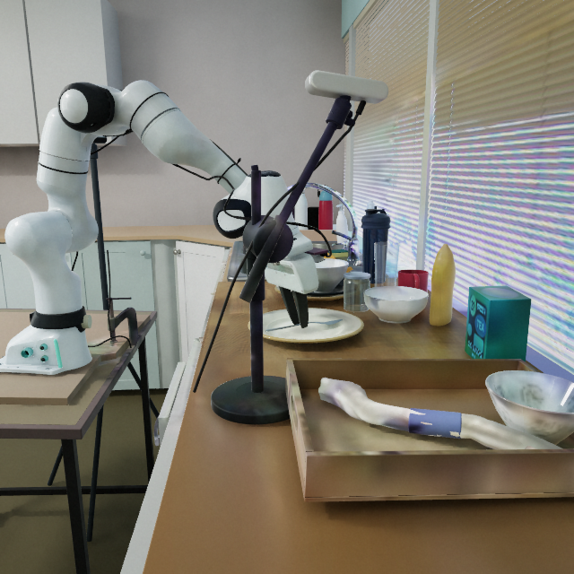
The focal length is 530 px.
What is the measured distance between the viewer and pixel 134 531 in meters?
0.599

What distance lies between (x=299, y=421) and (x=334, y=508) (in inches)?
4.11

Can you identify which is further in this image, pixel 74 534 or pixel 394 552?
pixel 74 534

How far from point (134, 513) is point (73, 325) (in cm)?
115.5

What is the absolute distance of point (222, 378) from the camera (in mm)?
953

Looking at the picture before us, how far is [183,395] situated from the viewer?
951mm

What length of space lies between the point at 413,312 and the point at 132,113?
2.502 ft

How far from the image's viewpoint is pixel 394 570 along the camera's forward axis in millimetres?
497

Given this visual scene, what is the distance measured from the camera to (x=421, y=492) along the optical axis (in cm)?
57.9

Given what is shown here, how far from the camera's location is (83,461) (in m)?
2.514

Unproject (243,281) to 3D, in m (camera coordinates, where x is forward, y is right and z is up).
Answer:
(1.746, -0.143, 0.019)

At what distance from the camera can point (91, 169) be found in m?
1.981

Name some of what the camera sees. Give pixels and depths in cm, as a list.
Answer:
- yellow bottle (439, 276): 122.0 cm
- green box (500, 332): 95.5 cm
- tall clear glass (382, 260): 154.2 cm

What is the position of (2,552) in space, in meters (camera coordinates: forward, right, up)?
(1.926, -1.032, -0.960)

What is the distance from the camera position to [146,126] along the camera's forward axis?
112.6 cm

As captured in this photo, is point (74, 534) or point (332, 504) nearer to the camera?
point (332, 504)

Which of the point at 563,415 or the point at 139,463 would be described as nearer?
the point at 563,415

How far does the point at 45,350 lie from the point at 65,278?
18.5cm
